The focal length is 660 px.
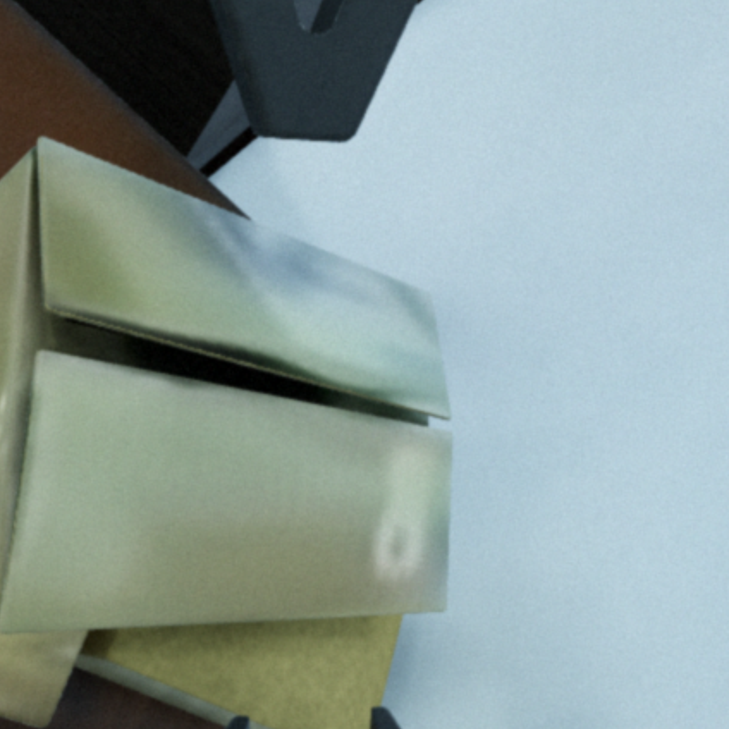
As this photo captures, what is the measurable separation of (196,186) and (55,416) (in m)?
0.259

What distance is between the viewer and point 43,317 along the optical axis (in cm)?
11.7

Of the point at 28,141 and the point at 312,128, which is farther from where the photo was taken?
the point at 28,141

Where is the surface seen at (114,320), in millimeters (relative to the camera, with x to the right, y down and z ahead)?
(-44, -8, 113)

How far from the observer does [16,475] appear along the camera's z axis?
0.352 feet

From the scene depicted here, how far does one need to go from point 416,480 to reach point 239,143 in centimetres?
91.3

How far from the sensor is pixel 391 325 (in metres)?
0.177

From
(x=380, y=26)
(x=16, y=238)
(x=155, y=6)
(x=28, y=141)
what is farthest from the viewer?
(x=155, y=6)

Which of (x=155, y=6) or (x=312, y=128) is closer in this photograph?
(x=312, y=128)

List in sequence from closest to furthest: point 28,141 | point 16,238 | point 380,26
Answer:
point 380,26, point 16,238, point 28,141

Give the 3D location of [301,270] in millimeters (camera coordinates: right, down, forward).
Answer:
(-16, -22, 160)

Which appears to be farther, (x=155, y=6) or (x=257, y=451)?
(x=155, y=6)

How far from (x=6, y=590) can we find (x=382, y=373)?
97mm

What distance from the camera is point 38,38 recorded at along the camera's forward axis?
29.8 centimetres

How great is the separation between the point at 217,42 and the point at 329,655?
149.9 centimetres

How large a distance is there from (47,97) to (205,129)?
3.635ft

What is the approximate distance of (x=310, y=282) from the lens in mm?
161

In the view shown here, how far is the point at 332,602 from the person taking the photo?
0.468ft

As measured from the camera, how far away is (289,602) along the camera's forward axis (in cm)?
13.5

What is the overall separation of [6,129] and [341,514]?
0.236 metres

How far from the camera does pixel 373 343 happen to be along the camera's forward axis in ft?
0.554

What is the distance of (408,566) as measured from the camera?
0.525 feet

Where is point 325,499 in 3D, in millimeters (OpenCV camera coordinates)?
(-9, 30, 146)
